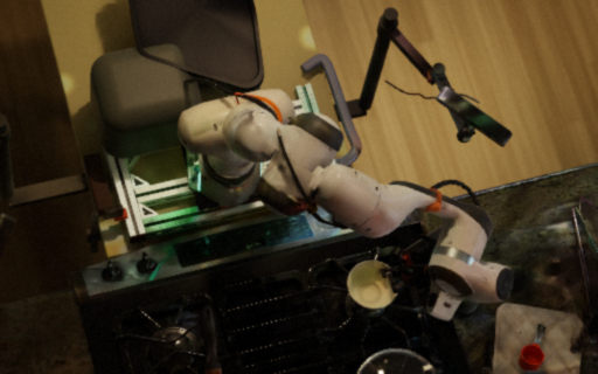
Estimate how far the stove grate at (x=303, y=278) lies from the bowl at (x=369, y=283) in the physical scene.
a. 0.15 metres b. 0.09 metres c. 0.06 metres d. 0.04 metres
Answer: a
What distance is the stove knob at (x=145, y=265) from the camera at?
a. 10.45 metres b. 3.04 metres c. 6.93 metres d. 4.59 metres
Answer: d
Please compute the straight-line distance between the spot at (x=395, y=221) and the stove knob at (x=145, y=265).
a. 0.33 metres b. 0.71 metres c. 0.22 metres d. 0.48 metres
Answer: b
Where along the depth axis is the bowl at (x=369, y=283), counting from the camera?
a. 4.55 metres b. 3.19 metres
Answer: a
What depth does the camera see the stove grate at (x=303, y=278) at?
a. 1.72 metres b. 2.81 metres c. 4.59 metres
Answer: c
